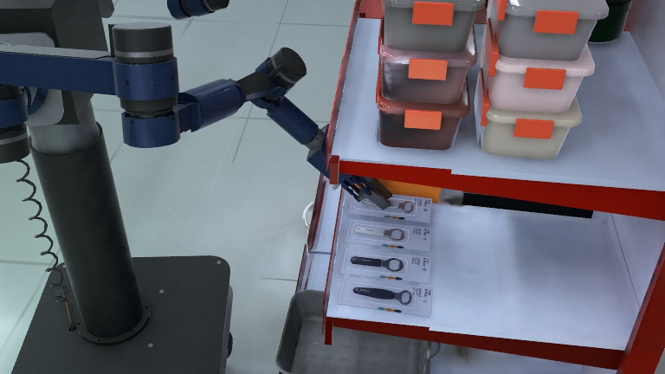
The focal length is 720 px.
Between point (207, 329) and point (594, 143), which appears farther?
point (207, 329)

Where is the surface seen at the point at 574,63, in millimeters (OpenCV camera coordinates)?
(313, -160, 929)

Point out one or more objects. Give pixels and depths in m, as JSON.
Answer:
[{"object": "black bottle opener", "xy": [380, 264], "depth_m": 1.310}, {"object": "food storage container", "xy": [422, 77], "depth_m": 0.954}]

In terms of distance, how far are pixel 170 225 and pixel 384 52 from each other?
2.058 meters

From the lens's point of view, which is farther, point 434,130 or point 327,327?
point 327,327

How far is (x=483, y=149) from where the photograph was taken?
1.043 m

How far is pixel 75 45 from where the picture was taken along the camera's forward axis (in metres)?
1.399

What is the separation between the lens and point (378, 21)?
1398 mm

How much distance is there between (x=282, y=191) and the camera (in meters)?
3.032

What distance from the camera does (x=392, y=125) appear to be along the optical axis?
1023mm

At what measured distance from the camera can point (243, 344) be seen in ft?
7.802

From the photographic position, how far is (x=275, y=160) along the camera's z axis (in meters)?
3.212

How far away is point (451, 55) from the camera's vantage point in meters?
0.945

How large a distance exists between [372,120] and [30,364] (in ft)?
4.044

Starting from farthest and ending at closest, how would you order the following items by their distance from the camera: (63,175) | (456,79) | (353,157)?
(63,175) > (353,157) > (456,79)

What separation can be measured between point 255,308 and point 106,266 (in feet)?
2.765

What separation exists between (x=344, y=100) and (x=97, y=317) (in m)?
1.034

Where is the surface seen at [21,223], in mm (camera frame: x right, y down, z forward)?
(-1240, 147, 2860)
